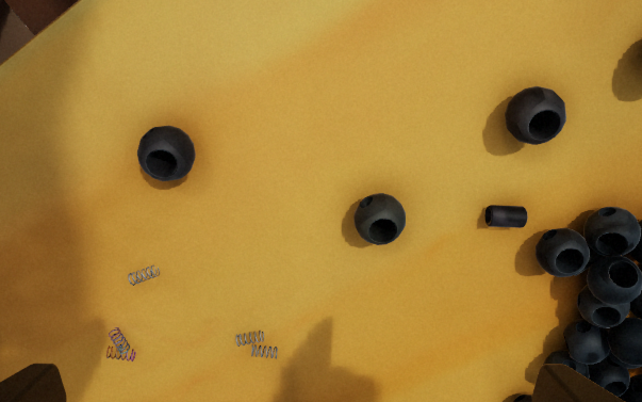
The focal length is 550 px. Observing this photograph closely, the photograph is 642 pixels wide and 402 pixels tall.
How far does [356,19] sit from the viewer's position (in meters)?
0.16

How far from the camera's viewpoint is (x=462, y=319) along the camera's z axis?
0.23 m

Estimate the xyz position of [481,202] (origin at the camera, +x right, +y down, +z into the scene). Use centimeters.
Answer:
(5.8, 0.0, 19.8)

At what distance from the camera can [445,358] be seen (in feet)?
0.78

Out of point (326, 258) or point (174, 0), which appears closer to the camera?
point (174, 0)

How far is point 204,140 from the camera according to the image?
18.2 centimetres

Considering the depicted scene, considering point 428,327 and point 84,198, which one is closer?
point 84,198

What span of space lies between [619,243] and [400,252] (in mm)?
76

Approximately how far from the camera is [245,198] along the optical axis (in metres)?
0.19

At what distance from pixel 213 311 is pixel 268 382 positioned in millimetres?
47

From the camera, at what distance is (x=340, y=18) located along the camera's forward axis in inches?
6.44

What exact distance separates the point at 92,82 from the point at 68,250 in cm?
6.8

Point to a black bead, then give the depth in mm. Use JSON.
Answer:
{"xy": [178, 156], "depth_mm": 167}

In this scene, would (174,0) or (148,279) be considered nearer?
(174,0)

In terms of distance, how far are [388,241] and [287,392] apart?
0.10 m

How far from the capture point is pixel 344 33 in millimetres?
166

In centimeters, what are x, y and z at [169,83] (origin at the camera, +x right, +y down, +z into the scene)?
(-4.8, -3.7, 17.2)

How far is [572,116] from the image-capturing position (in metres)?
0.18
